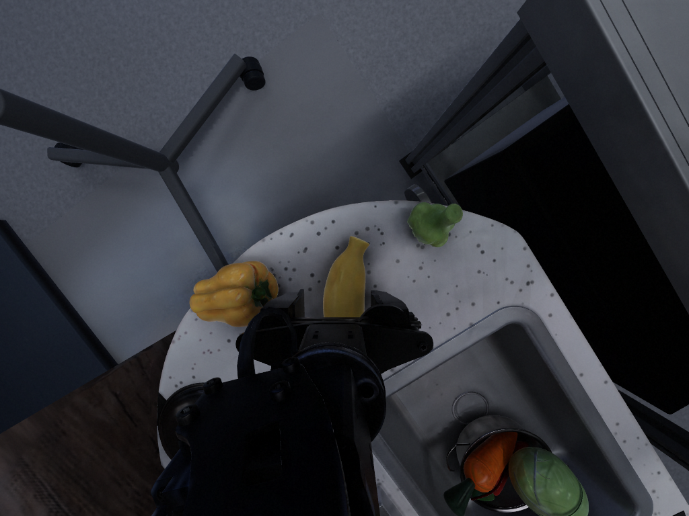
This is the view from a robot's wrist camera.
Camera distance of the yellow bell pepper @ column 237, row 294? Around 0.170 metres.
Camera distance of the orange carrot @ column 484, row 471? Around 0.249 metres.
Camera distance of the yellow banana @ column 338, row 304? Around 0.188 metres.
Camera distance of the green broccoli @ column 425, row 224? Around 0.188 metres.
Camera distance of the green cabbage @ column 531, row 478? Around 0.238 metres.
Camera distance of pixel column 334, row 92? Around 0.721 metres.
